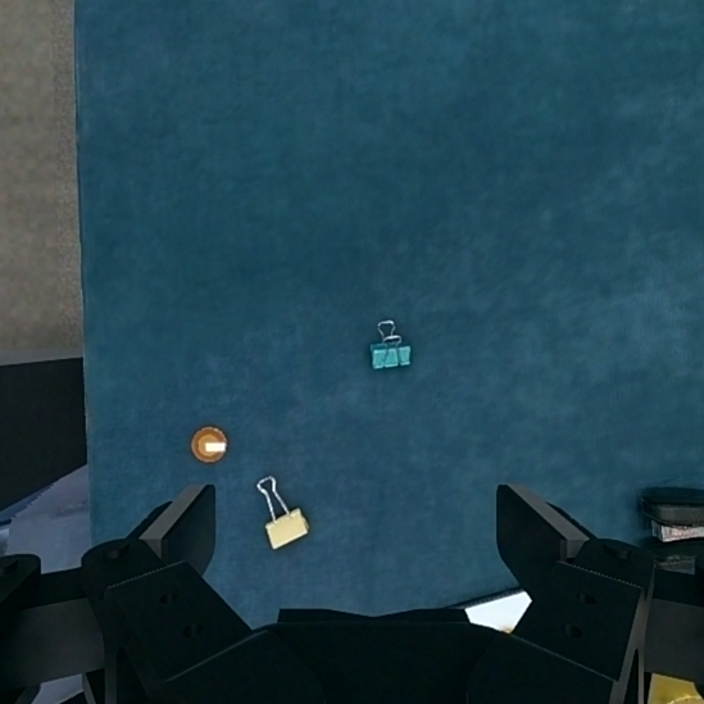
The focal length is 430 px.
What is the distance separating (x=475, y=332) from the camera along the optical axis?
39.0 cm

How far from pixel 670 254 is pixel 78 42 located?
55.5cm

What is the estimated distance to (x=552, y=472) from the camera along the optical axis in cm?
40.0

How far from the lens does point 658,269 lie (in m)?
0.396

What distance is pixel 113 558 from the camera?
0.279 feet

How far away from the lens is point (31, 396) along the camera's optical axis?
44.1 centimetres

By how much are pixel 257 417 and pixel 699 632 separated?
1.098 feet

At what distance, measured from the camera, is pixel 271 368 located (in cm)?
38.2

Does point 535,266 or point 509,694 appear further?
point 535,266

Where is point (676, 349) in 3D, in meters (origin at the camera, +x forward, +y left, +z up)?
(0.401, -0.290, 0.003)

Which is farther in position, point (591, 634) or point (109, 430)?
point (109, 430)

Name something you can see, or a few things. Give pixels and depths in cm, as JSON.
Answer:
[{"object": "teal binder clip", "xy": [390, 353], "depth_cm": 37.3}, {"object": "yellow binder clip", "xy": [281, 530], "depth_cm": 37.9}]

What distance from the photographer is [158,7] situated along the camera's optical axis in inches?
14.23

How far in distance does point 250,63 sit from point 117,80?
0.118m

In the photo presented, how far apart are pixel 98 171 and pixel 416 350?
1.053 ft

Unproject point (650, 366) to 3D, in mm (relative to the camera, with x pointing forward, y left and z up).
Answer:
(400, -267, -12)

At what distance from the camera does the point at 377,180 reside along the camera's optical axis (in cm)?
37.9
